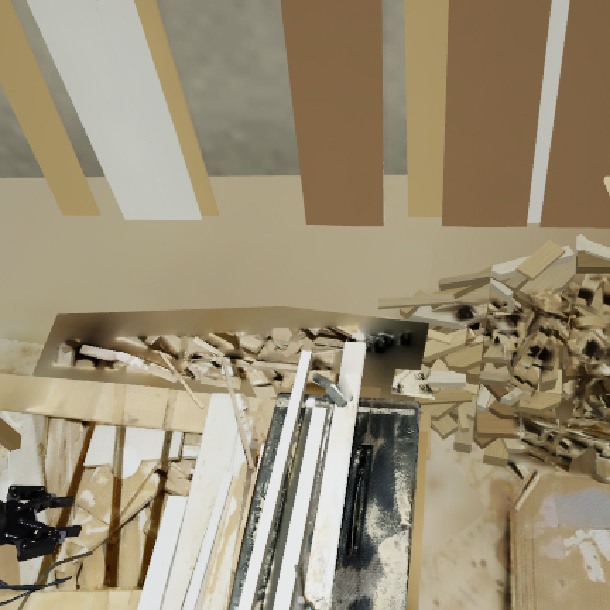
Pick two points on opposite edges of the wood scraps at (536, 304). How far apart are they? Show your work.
Actual span ≈ 16.6 cm
Opposite edges: (518, 303), (568, 306)
Apparent span = √((568 − 518)² + (306 − 303)²) = 50 px
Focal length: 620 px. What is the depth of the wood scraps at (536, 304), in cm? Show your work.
Distance from the camera = focal length × actual span / apparent span = 620 × 16.6 / 50 = 205.8 cm
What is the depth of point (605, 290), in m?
2.141
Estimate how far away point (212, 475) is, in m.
1.586
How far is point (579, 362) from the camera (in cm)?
216.3
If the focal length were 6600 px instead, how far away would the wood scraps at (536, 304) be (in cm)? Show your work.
Distance from the camera = focal length × actual span / apparent span = 6600 × 16.6 / 50 = 2191.2 cm
